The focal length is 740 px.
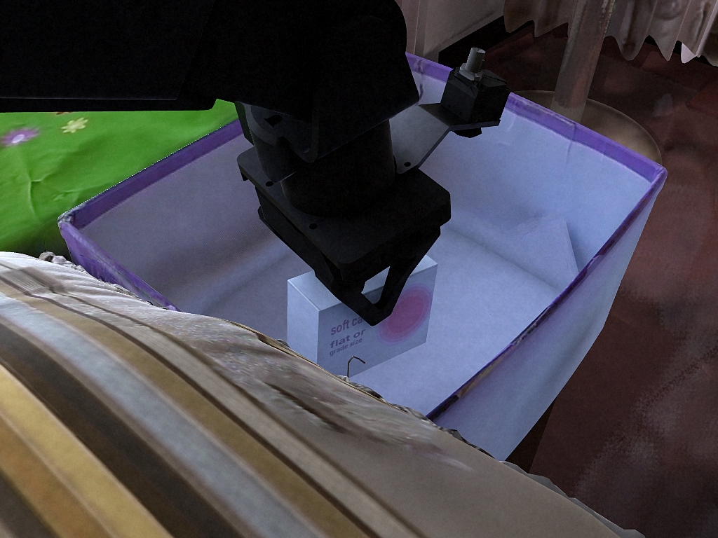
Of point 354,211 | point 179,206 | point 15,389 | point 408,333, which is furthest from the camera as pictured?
point 179,206

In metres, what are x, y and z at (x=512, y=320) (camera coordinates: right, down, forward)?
(0.120, 0.040, 0.577)

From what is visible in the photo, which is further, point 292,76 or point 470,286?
point 470,286

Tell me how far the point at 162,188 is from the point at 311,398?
28.0 cm

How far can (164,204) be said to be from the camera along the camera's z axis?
0.486 meters

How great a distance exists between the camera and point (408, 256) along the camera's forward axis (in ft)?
1.251

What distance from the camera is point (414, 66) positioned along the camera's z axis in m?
0.587

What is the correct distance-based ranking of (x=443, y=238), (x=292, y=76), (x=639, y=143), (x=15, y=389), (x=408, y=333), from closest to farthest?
(x=15, y=389), (x=292, y=76), (x=408, y=333), (x=443, y=238), (x=639, y=143)

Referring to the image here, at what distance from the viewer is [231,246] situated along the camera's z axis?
0.561m

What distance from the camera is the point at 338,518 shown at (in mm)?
193

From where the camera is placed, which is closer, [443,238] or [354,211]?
[354,211]

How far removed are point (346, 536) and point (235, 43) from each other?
16.6cm

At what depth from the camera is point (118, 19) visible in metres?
0.198

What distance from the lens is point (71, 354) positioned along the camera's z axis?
0.742ft

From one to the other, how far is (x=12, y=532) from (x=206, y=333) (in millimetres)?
96

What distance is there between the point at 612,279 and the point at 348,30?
0.973ft

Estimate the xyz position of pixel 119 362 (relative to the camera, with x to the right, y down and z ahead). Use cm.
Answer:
(-7.3, 2.9, 22.7)

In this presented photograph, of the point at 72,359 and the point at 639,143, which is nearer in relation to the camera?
the point at 72,359

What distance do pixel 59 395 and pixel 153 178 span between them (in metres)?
0.280

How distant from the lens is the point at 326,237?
34.3 cm

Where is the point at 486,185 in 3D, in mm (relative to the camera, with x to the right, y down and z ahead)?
(104, -68, 605)

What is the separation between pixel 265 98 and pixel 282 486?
147 millimetres

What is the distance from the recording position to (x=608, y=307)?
0.549m
